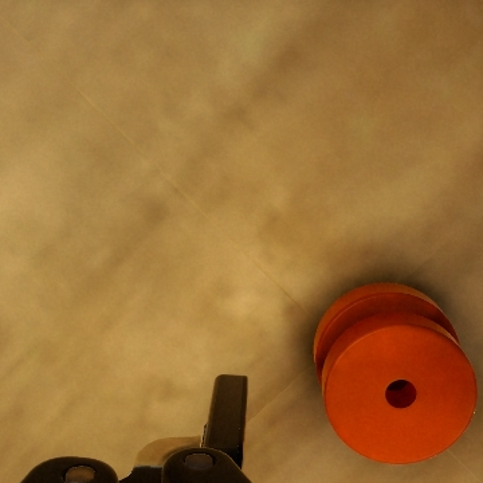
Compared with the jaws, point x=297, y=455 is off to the left.
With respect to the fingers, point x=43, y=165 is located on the left.
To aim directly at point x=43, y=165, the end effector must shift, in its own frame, up.
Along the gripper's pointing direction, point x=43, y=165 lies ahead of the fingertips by 2.8 cm.
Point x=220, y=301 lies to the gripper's left.
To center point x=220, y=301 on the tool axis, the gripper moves 3.8 cm left and 1.8 cm up.
